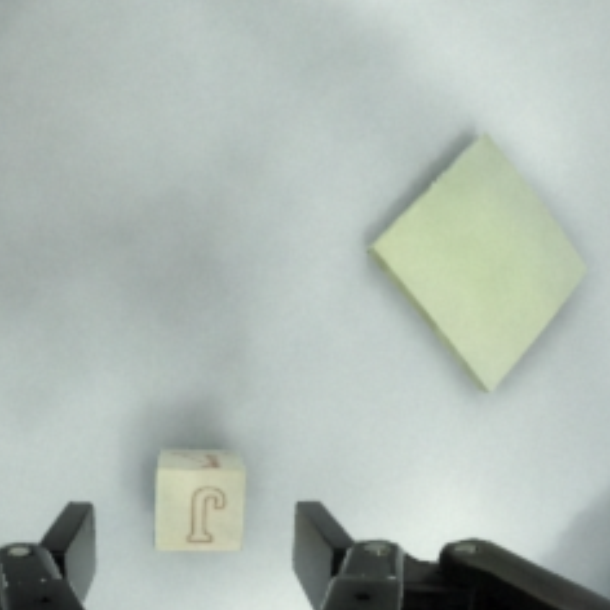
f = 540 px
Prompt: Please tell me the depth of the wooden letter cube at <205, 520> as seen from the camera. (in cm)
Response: 16.3

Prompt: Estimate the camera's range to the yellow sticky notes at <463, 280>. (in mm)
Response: 211

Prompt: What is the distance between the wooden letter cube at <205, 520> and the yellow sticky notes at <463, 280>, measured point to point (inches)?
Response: 5.2

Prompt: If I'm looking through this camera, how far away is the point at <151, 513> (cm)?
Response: 18.8

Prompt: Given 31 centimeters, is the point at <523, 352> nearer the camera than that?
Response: yes

